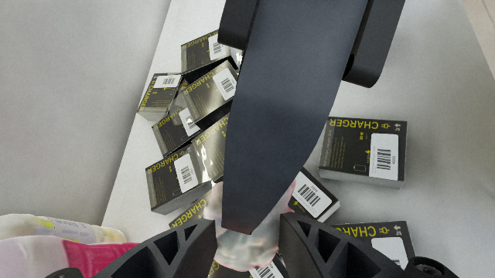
Left of the end effector or right of it, where's the black box seen at <381, 159>? right
At what distance from the camera does the black box seen at <381, 159> appear? Use millimetres. Leave out the unit. 284
